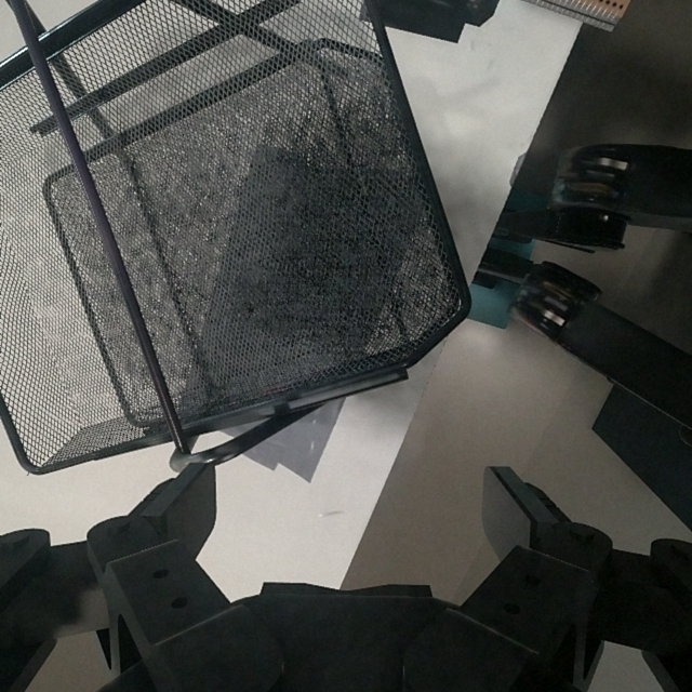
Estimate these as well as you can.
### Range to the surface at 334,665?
Around 64 mm

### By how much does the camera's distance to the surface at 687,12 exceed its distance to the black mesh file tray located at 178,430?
Around 718 mm

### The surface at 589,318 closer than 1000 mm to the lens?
Yes

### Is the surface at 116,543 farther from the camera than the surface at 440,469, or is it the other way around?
The surface at 440,469

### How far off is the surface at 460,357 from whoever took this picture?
Around 1191 mm

